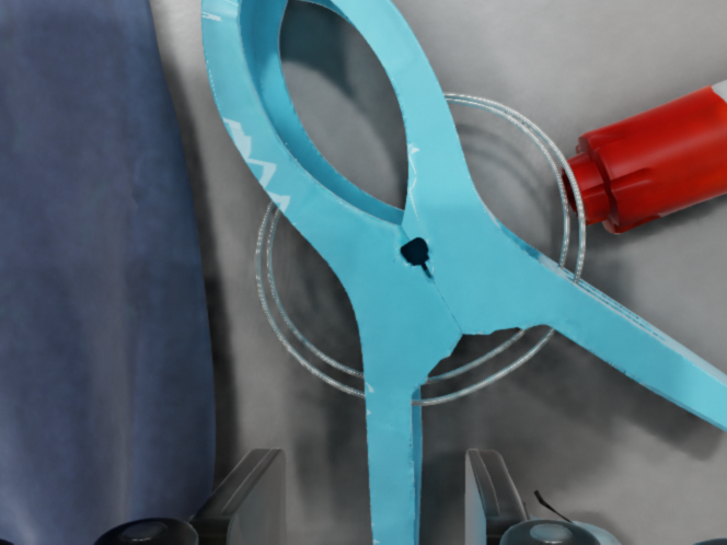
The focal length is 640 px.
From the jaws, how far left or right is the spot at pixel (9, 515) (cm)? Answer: left by 7.4 centimetres
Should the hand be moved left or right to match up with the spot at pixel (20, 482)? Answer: left
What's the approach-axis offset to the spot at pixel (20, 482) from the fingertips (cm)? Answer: ~0.5 centimetres
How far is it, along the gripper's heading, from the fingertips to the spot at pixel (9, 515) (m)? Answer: ~0.008 metres
